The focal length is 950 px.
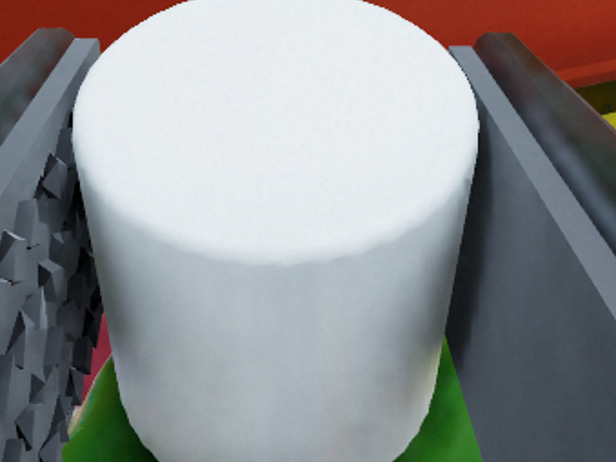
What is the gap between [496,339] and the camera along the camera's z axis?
6.7 cm

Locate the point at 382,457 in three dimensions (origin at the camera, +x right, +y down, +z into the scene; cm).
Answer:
(0.6, 1.9, 8.3)

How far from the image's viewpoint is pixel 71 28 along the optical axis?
12.9 cm

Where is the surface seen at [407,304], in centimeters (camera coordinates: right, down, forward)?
(0.7, 0.5, 6.8)

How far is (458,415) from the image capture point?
0.096 meters

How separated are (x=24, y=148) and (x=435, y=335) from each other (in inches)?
1.42

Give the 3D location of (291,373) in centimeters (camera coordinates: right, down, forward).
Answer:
(-0.1, 1.0, 6.9)

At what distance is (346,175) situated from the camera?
0.063m

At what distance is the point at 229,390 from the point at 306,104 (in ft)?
0.071

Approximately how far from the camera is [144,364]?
0.243 feet

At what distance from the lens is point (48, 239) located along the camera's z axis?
0.066 m

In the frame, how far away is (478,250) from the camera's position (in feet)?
0.239

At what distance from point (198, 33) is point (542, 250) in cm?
3.3

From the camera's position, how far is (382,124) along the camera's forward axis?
6.7cm

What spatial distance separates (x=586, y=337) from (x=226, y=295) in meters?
0.024

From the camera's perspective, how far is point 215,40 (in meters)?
0.073
